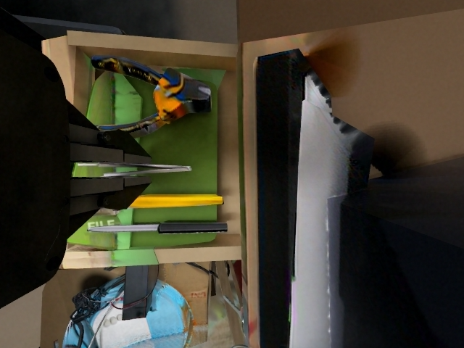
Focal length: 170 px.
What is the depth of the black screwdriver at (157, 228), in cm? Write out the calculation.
Real size ≈ 14.0 cm
Opposite edges: (87, 228), (227, 228)
Apparent size = 227 - 87 = 140 px
Distance = focal length * real size / apparent size = 170 * 14.0 / 140 = 17.0 cm
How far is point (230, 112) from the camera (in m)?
0.200
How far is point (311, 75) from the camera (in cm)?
12.0
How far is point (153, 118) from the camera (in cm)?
15.7
